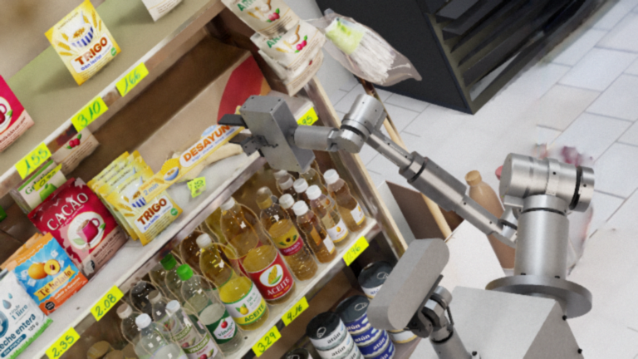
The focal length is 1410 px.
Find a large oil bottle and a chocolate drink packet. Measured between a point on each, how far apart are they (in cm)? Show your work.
Large oil bottle: at (238, 223), depth ≈ 289.1 cm
Chocolate drink packet: at (70, 215), depth ≈ 274.8 cm
Offset in the image plane ≈ 32.0 cm
Depth offset = 289.1 − 274.8 = 14.3 cm
Distance = √(offset in the image plane² + depth offset²) = √(32.0² + 14.3²) = 35.0 cm
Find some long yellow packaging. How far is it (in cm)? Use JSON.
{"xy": [213, 142], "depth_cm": 271.1}
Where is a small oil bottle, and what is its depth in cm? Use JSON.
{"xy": [353, 220], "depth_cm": 307.5}
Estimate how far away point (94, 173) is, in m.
2.85
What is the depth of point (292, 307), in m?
3.01
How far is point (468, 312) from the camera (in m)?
2.10
